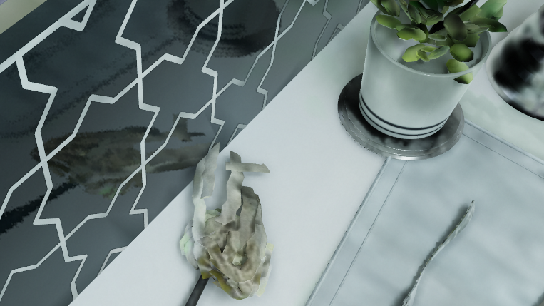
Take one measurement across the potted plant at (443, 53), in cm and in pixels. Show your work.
Physical span ≈ 11.9 cm
Endpoints: (367, 47), (488, 57)
Span in the image = √((488 - 367)² + (57 - 47)²) = 121 px
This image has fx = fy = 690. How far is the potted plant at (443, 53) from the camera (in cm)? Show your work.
Distance = focal length · physical span / span in the image = 690 · 11.9 / 121 = 67.9 cm
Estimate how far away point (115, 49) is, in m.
0.485
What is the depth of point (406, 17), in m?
0.738
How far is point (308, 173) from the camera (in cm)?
75.8
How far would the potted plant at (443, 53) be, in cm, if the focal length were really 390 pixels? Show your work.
Distance = focal length · physical span / span in the image = 390 · 11.9 / 121 = 38.4 cm
